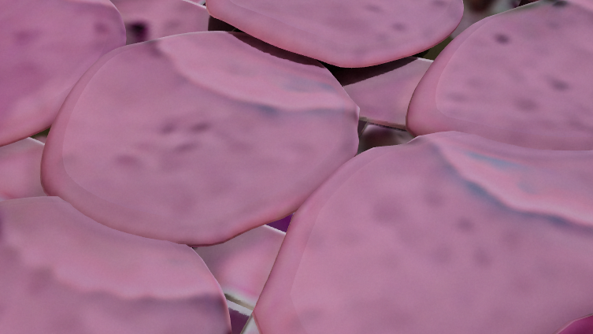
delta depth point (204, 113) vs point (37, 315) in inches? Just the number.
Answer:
1.7
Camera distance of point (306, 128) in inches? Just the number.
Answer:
8.6
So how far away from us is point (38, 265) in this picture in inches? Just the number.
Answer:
7.5
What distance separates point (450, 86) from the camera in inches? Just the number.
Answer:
9.1
